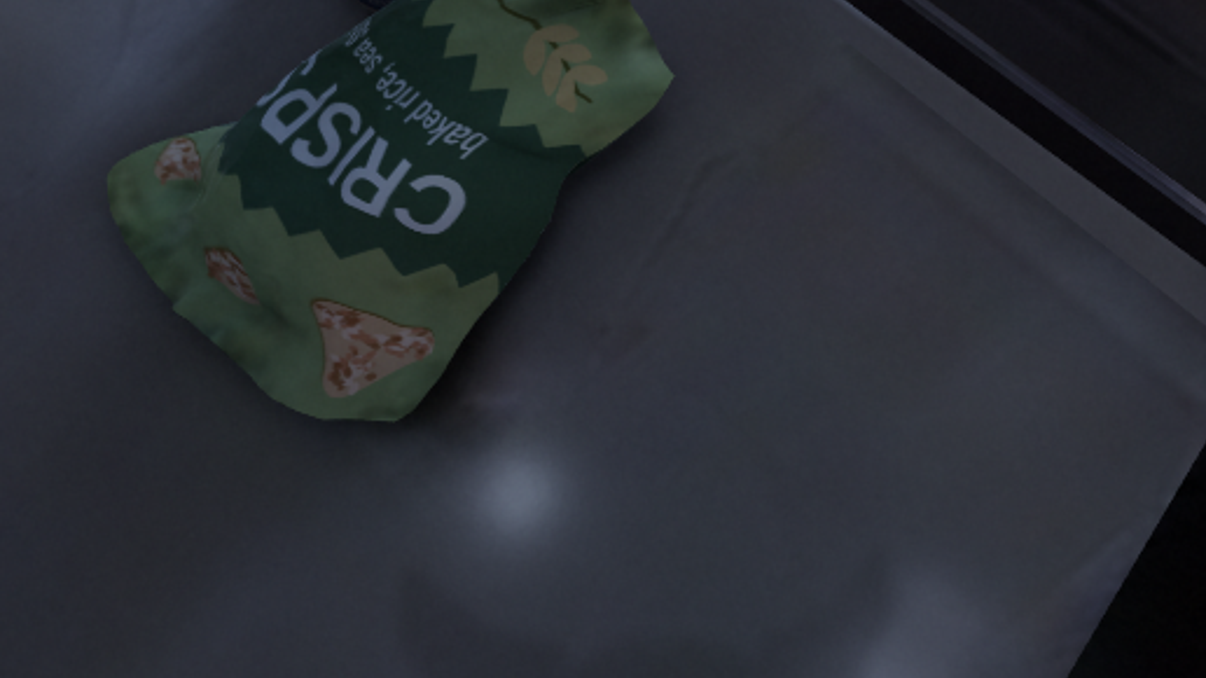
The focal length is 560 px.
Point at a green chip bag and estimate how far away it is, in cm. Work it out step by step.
Pixel: (470, 115)
Edges: (197, 327), (658, 51)
Span in the image = √((658 - 197)² + (327 - 51)²) = 537 px
Real span ≈ 22.9 cm
Depth = focal length × real span / span in the image = 560 × 22.9 / 537 = 23.9 cm
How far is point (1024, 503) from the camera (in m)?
0.256
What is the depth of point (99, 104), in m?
0.275
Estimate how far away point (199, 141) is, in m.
0.252
